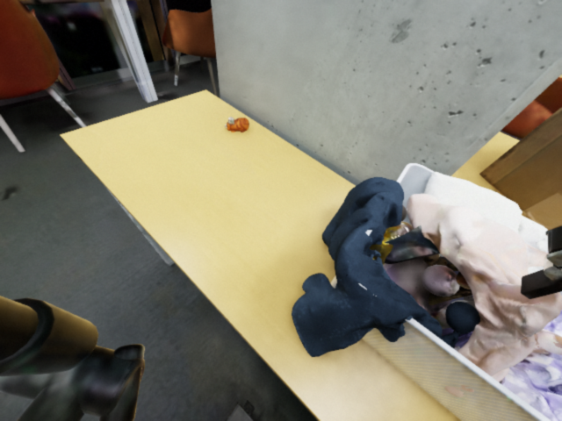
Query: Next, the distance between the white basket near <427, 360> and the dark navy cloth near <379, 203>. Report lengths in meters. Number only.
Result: 0.207
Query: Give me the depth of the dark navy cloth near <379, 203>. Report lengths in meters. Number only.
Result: 0.318
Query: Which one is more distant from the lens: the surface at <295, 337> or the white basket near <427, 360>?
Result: surface at <295, 337>
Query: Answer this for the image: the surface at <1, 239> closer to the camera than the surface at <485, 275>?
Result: Nope
